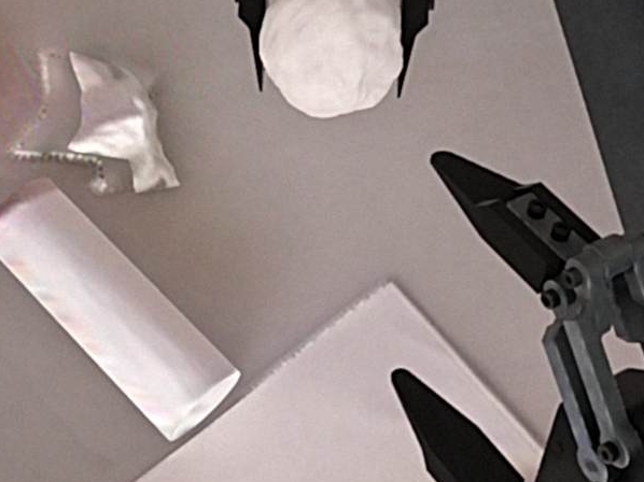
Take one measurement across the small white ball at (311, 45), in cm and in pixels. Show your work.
Actual size ~ 6.3 cm
Edges: (259, 49), (399, 40)
Apparent size = sqrt((399 - 259)**2 + (49 - 40)**2) = 140 px
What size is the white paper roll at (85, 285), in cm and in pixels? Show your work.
Actual size ~ 13.4 cm
Edges: (3, 201), (209, 412)
Apparent size = sqrt((209 - 3)**2 + (412 - 201)**2) = 295 px
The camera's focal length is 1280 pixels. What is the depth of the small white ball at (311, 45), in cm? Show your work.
Distance from the camera = focal length * actual size / apparent size = 1280 * 6.3 / 140 = 57.6 cm
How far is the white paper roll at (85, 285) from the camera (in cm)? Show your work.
Distance from the camera = focal length * actual size / apparent size = 1280 * 13.4 / 295 = 58.1 cm
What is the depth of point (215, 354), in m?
0.559
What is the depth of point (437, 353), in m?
0.575
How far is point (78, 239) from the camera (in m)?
0.580
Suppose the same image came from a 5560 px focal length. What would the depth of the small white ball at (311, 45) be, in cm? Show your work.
Distance from the camera = focal length * actual size / apparent size = 5560 * 6.3 / 140 = 250.2 cm
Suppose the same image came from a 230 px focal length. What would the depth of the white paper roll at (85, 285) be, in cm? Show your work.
Distance from the camera = focal length * actual size / apparent size = 230 * 13.4 / 295 = 10.4 cm
